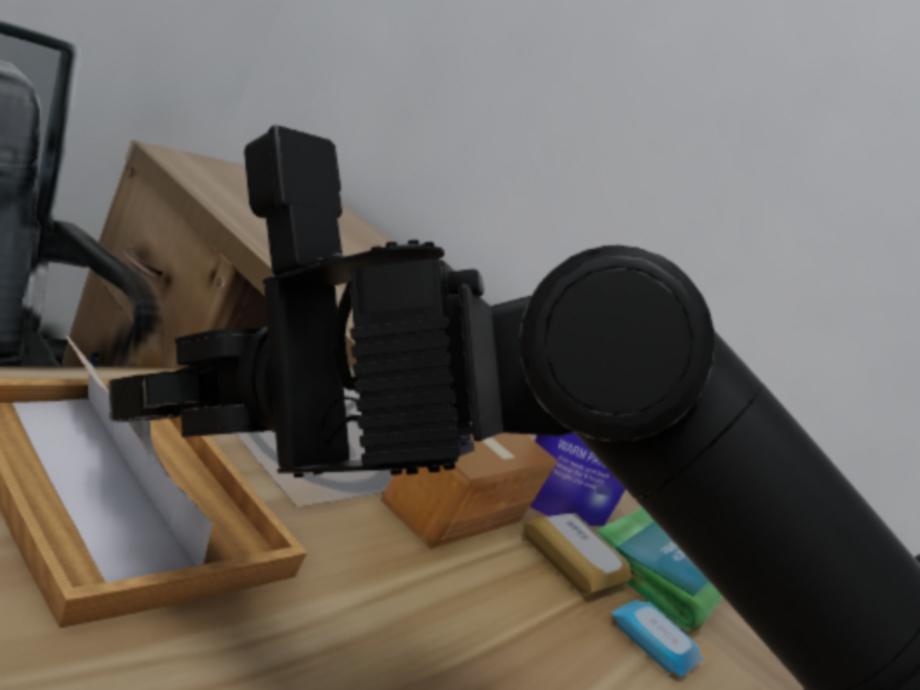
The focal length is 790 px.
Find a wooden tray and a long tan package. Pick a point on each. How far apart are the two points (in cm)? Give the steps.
Wooden tray: pixel (40, 543), depth: about 41.7 cm
Long tan package: pixel (559, 533), depth: about 73.9 cm
Gap across the image: about 35.0 cm
Depth gap = 73.9 - 41.7 = 32.2 cm
Distance = sqrt(gap across the image^2 + depth gap^2) = sqrt(35.0^2 + 32.2^2) = 47.6 cm
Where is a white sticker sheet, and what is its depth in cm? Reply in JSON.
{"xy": [134, 504], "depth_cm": 51.4}
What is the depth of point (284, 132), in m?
0.381
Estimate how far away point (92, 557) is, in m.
0.450
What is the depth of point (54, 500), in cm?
47.8
